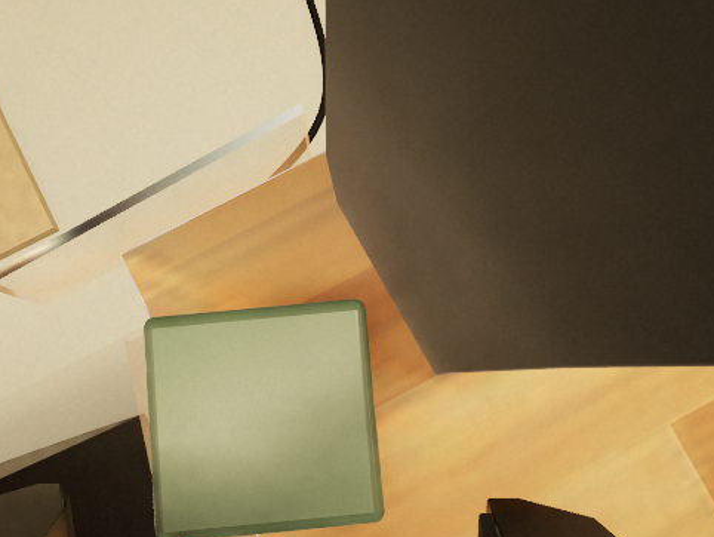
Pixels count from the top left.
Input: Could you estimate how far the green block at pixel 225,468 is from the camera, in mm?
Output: about 84 millimeters
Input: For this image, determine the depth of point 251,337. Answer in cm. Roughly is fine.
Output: about 9 centimeters
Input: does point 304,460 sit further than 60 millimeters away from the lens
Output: yes
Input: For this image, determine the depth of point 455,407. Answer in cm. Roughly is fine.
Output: about 14 centimeters
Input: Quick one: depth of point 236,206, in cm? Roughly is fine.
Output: about 14 centimeters
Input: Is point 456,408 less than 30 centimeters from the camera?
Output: yes
